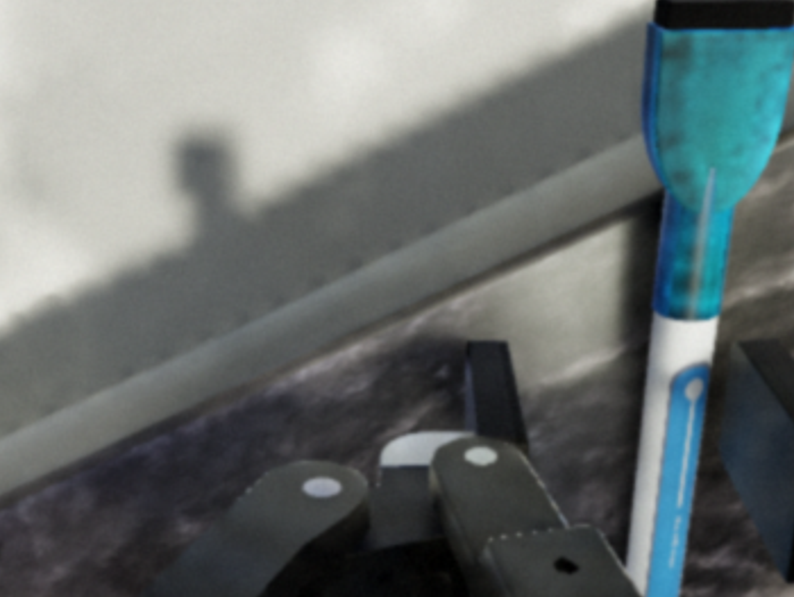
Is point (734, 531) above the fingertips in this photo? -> No.
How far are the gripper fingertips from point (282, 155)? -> 207 millimetres.
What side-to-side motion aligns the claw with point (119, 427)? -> Left: 87 millimetres.
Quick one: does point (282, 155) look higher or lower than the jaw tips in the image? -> Higher.
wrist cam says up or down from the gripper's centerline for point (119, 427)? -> Down.
